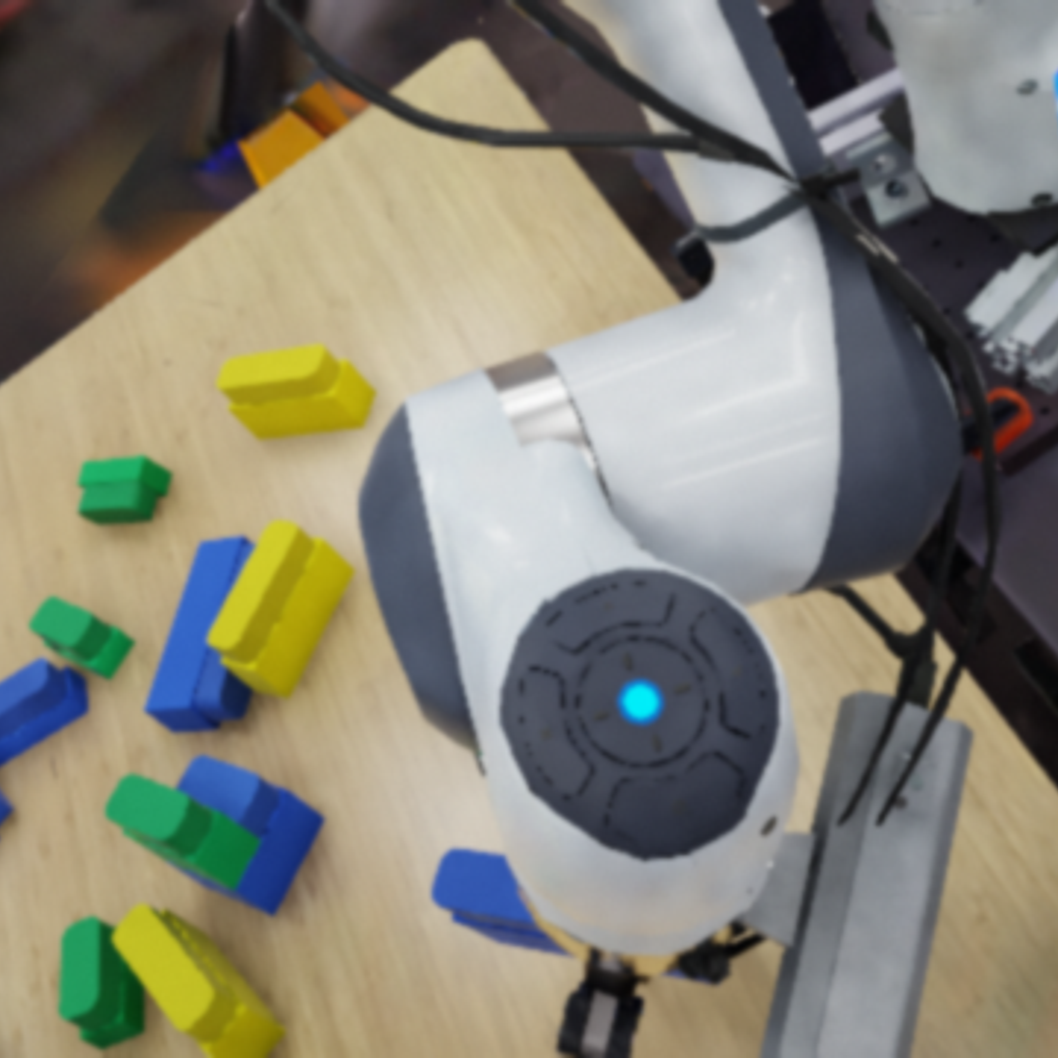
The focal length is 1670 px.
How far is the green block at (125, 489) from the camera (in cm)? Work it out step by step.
True size ≈ 6.4 cm
Edge pixels: (82, 493), (167, 487)
Size in pixels = √((167 − 82)² + (493 − 487)²) = 85 px
Depth = focal length × true size / size in pixels = 1670 × 6.4 / 85 = 125.7 cm
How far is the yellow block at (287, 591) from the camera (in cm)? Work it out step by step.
True size ≈ 10.0 cm
Edge pixels: (241, 679), (317, 538)
Size in pixels = √((317 − 241)² + (679 − 538)²) = 160 px
Depth = focal length × true size / size in pixels = 1670 × 10.0 / 160 = 104.4 cm
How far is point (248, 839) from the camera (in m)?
0.927
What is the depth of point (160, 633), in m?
1.140
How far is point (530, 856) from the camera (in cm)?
44.6
